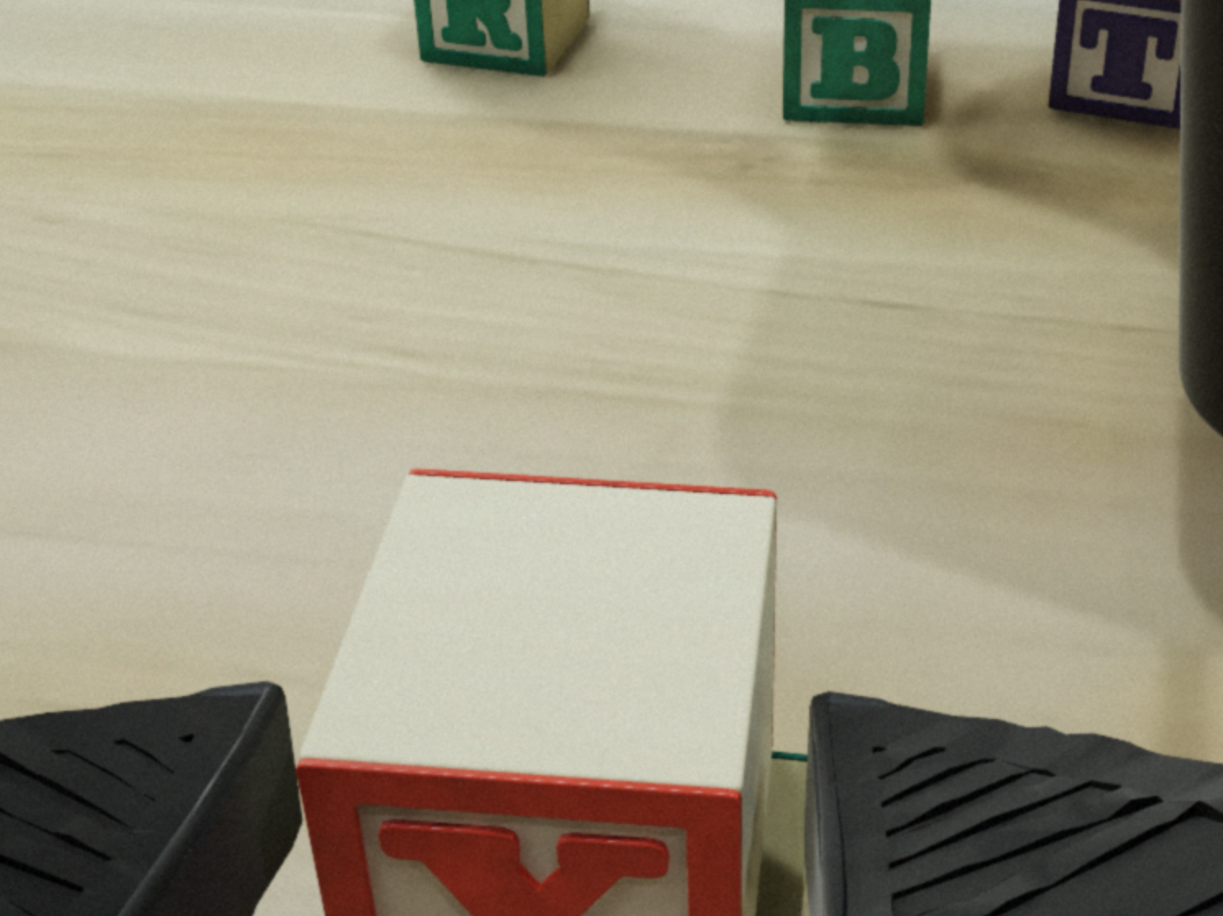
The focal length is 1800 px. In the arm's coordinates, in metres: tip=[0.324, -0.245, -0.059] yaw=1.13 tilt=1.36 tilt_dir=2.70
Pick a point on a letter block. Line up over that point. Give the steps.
Letter block: pixel (859, 50)
Going straight down, the gripper lands at: (564, 894)
Gap right in the picture ≈ 0.036 m
Gap up in the picture ≈ 0.235 m
Picture right, in the arm's axes = (cos(yaw), sin(yaw)) = (cos(1.13), sin(1.13)) = (0.427, 0.904)
Picture up, in the arm's axes = (-sin(yaw), cos(yaw)) = (-0.904, 0.427)
Move = gap right × picture right + gap up × picture up = 0.036 × (0.427, 0.904) + 0.235 × (-0.904, 0.427) = (-0.197, 0.133) m
New position = tip + move = (0.324, -0.245) + (-0.197, 0.133) = (0.127, -0.112) m
Length of the move = √((-0.197)² + 0.133²) = 0.238 m
Lined up before moving (within 0.02 m)? 0.238 ≥ 0.02, so no
